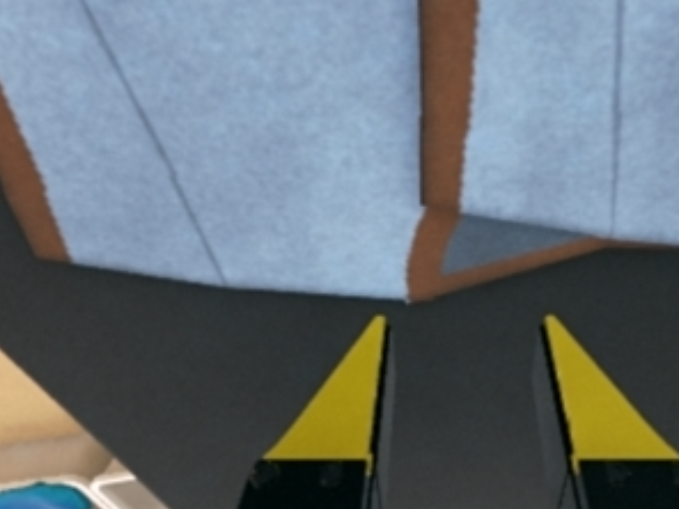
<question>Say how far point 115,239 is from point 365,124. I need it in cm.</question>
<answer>10.8</answer>
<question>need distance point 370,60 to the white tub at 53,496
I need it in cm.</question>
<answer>182.0</answer>
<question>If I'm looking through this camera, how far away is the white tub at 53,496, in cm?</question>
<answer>169.1</answer>
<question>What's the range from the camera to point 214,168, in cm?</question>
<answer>19.4</answer>
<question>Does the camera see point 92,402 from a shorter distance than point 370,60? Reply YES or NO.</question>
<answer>NO.</answer>
